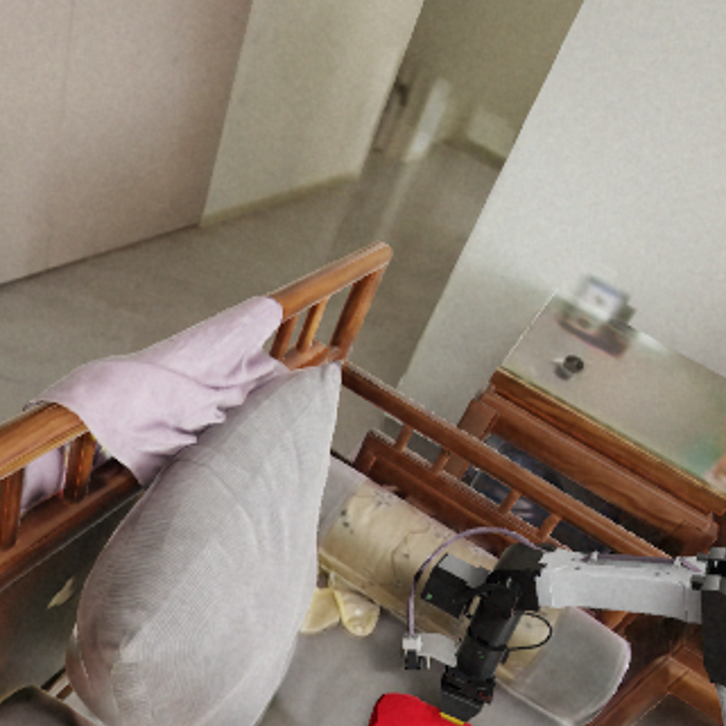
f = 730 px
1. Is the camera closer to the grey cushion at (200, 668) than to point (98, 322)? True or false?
true
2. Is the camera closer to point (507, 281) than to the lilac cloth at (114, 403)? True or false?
false
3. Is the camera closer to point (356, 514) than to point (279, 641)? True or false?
false
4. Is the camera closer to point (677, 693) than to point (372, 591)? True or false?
false
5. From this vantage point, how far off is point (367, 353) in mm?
2720 mm
